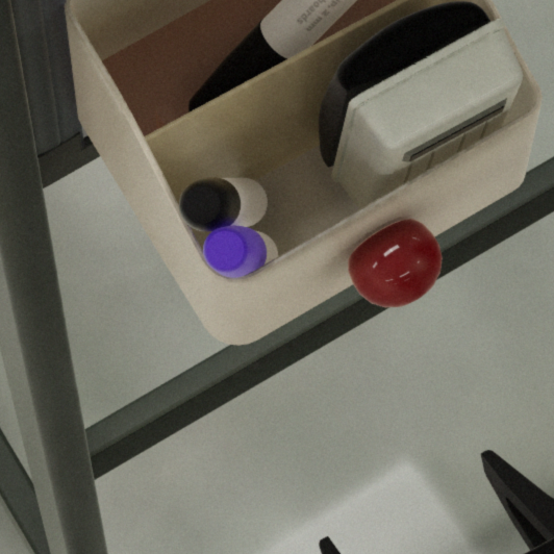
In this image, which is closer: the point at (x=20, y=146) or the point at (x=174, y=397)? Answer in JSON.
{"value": "point at (x=20, y=146)"}
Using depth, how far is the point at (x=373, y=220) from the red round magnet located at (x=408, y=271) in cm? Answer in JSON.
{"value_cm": 2}
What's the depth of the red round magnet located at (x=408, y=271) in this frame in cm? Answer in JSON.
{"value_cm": 132}
